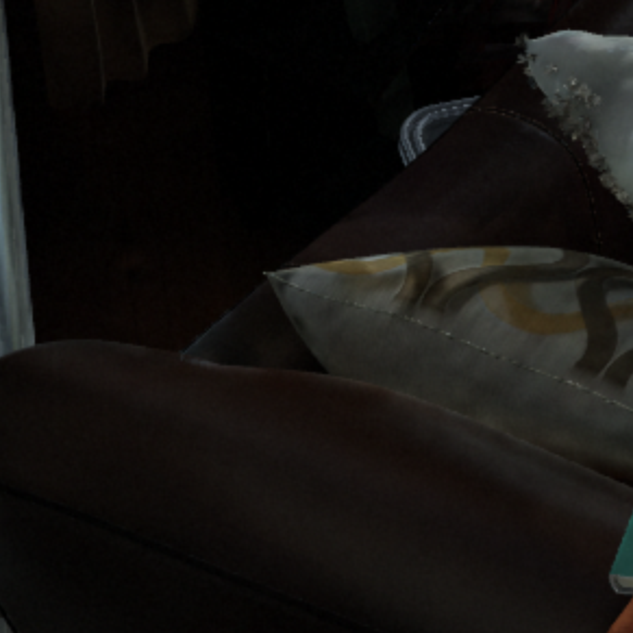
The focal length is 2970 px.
- Which one is farther, camera-wise: the spot at [568, 153] or the spot at [468, 394]?
- Probably the spot at [568, 153].
- Is it the spot at [497, 38] or the spot at [540, 299] that's farther from the camera?
- That's the spot at [497, 38].
- Is the camera more than 0.91 m away from the spot at [416, 564]? (yes/no)
- yes
- From where this photo was taken, how far away is the spot at [85, 507]?
- Roughly 2.02 m from the viewpoint.
- What's the camera depth reading for the spot at [227, 453]?
- I'd say 1.96 m.
- How far is the spot at [568, 153] away from the spot at [497, 38]?
- The distance is about 1.06 m.
